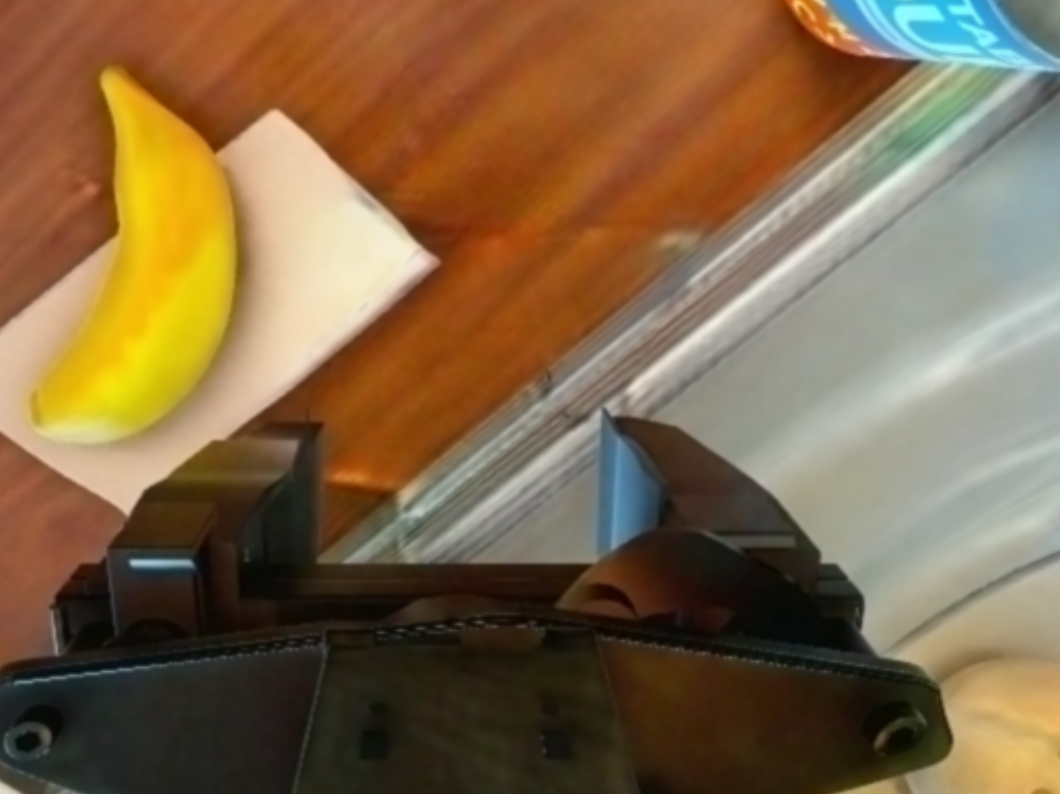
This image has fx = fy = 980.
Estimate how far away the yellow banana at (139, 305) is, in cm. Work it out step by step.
Physical span ≈ 7.7 cm
Edge pixels: (110, 440), (181, 121)
Span in pixels = √((181 - 110)² + (440 - 121)²) = 327 px
Distance = focal length · physical span / span in pixels = 980 · 7.7 / 327 = 23.1 cm
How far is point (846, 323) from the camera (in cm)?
20.9
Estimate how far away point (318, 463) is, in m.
0.16
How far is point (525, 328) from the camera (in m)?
0.27
